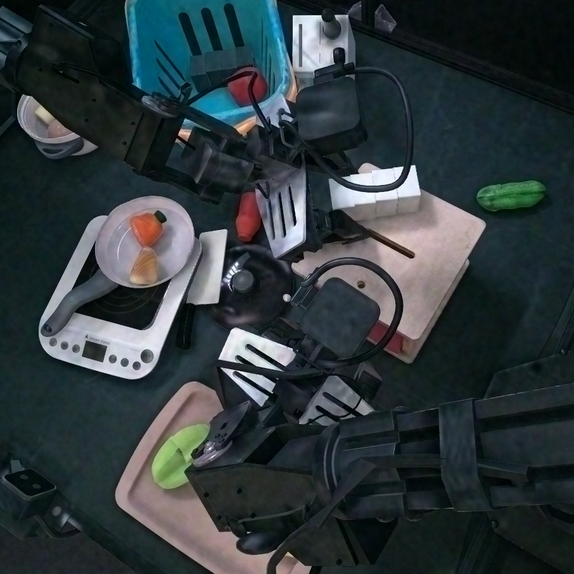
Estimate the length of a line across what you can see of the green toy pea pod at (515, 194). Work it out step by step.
Physical size ≈ 8.5 cm
Endpoints: (477, 200), (545, 191)
Size in pixels = sqrt((545 - 477)^2 + (200 - 191)^2) = 69 px
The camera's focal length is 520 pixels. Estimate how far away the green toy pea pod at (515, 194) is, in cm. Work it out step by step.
Distance from the camera = focal length * physical size / size in pixels = 520 * 8.5 / 69 = 64.1 cm
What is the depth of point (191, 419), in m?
0.582
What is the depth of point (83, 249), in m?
0.638
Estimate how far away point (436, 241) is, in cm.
53.0
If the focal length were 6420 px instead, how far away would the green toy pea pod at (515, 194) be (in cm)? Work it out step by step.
Distance from the camera = focal length * physical size / size in pixels = 6420 * 8.5 / 69 = 790.9 cm
